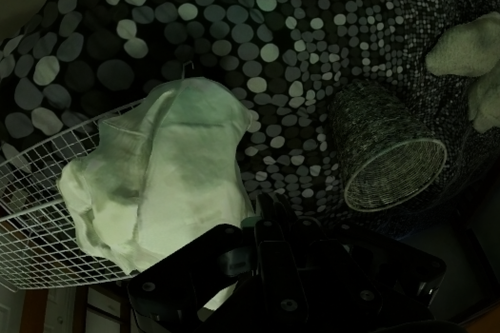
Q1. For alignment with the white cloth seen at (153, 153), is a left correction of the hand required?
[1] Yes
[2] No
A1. 1

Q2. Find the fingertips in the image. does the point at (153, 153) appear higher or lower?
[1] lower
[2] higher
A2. 2

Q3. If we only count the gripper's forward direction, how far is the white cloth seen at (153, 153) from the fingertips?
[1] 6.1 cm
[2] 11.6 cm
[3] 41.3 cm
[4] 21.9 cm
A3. 2

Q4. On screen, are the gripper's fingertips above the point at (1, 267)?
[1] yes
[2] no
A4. 1

